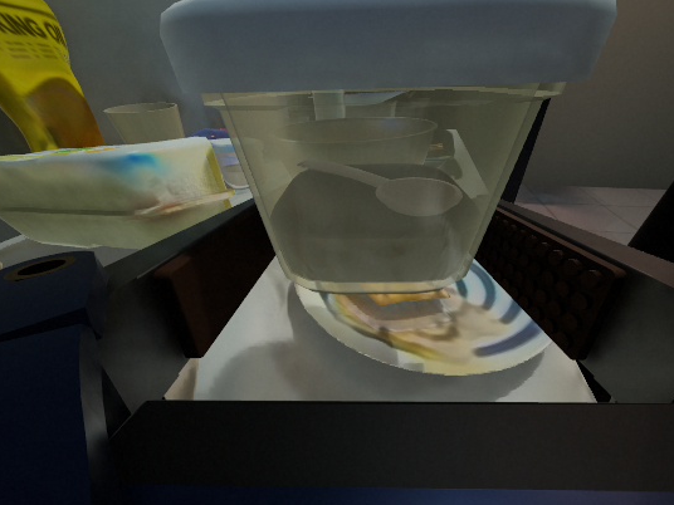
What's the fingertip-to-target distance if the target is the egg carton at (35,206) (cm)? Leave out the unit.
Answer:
31.2
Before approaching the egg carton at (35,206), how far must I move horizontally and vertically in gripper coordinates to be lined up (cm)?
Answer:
left 29.3, then down 2.6
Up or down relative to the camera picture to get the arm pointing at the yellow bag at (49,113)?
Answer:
up
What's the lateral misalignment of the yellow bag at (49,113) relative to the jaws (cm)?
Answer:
left 36.1
